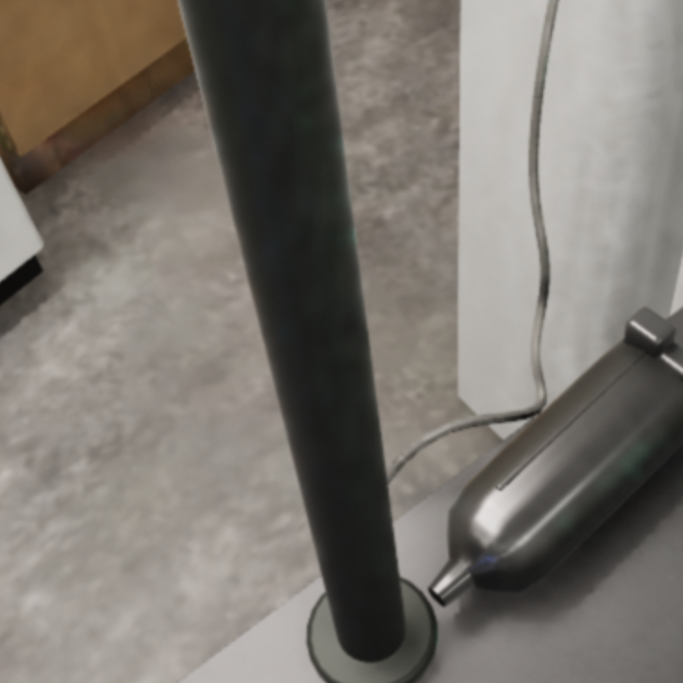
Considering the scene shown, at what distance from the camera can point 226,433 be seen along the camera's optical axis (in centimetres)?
146.6

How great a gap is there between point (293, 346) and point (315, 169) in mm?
57

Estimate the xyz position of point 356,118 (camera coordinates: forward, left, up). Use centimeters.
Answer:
(176.9, -2.4, 34.6)

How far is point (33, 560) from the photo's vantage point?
1.396 metres

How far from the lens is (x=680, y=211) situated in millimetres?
1026

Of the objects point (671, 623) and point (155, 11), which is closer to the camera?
point (671, 623)

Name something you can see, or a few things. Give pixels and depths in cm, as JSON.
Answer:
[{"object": "dark grey cylinder", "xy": [620, 438], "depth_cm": 44.0}]

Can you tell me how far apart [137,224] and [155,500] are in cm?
46.8

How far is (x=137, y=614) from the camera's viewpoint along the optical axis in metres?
1.337

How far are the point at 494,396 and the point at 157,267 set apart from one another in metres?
0.574

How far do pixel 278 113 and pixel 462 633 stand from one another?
0.933 ft

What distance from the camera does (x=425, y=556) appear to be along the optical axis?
1.537ft

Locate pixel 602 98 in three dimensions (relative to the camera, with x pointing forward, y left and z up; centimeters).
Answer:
(87.7, -20.3, 18.9)

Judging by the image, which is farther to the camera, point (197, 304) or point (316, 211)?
point (197, 304)

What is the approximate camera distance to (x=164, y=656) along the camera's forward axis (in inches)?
51.28

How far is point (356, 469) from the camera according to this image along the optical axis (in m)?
0.325

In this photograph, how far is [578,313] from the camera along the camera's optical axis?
3.549 feet

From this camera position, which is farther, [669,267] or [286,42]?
[669,267]
